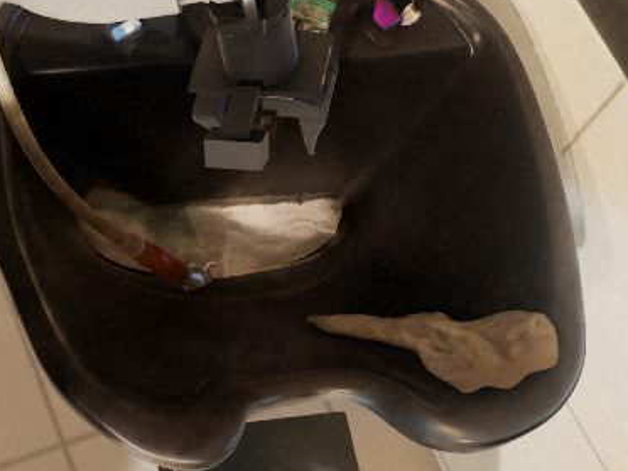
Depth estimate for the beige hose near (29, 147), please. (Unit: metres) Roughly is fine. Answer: 1.1 metres.
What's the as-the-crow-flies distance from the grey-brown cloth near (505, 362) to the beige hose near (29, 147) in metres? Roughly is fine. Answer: I'd say 0.5 metres.
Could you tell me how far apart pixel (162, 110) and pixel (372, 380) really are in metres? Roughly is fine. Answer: Roughly 0.4 metres in a straight line.
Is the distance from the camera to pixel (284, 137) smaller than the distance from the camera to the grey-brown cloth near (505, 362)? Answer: no
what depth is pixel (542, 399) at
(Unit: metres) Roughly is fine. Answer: I'd say 1.1 metres.
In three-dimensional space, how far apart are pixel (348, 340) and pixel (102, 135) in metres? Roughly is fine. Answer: About 0.3 metres apart.
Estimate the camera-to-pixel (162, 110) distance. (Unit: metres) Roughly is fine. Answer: I'd say 1.3 metres.
